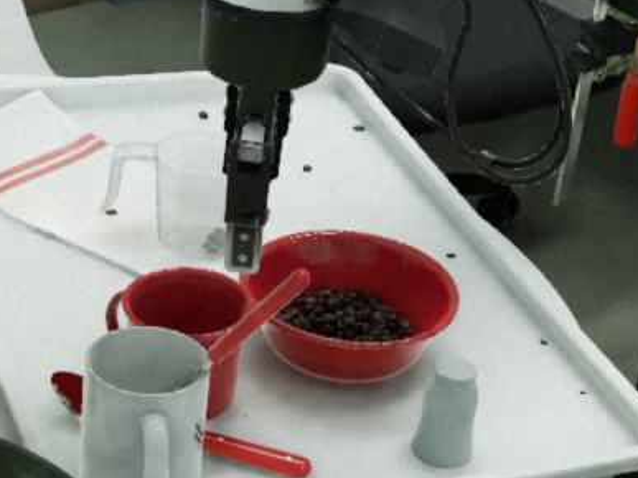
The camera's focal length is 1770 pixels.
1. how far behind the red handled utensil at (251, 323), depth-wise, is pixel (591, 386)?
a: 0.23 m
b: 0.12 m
a
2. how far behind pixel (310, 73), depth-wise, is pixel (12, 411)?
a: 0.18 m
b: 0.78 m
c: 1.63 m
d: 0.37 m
a
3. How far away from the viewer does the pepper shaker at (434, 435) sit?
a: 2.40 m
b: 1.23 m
b
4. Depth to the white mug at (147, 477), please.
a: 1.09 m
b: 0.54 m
a
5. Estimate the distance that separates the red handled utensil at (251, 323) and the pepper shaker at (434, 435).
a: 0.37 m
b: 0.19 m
b
